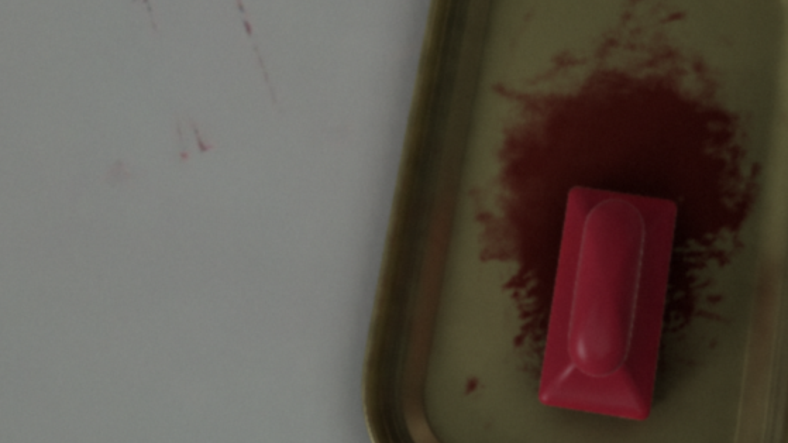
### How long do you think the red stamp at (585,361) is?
4.1 cm

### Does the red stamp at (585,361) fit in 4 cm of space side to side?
Yes

